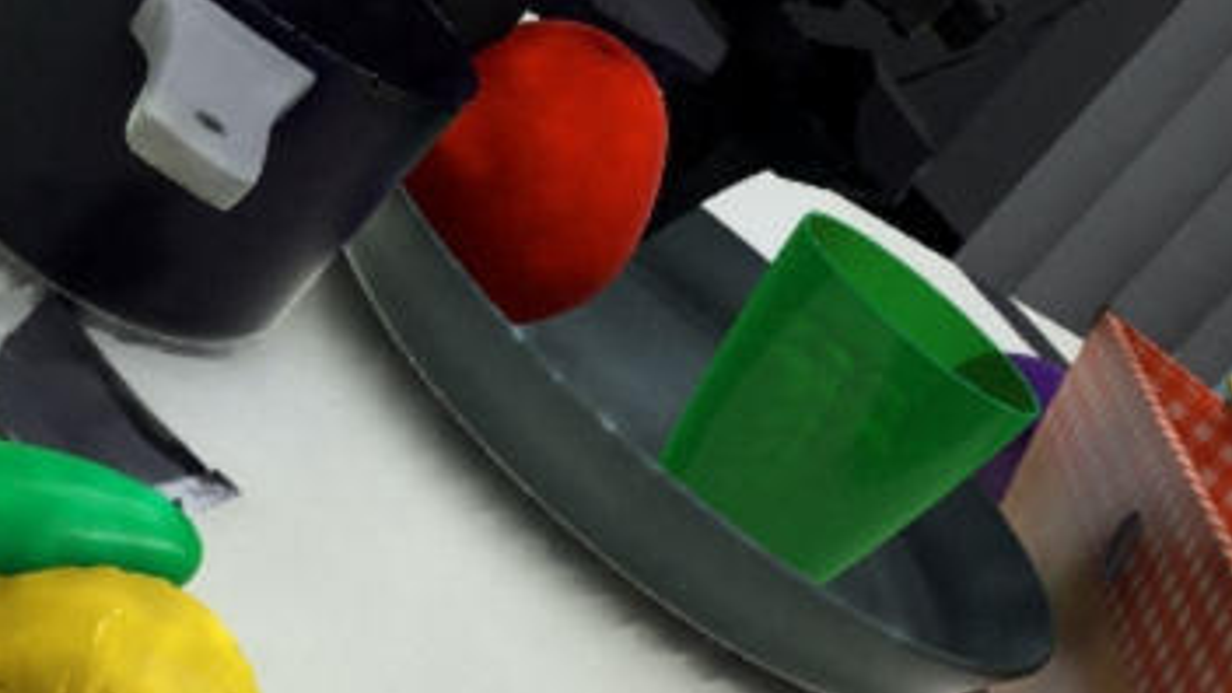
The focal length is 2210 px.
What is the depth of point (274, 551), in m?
0.442
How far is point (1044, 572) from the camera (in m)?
0.650
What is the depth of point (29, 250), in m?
0.461
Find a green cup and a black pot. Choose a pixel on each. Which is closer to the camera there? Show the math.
Green cup: pixel (827, 386), depth ≈ 54.7 cm
Black pot: pixel (229, 103), depth ≈ 40.2 cm
Compare the depths: 40.2 < 54.7
Closer: black pot
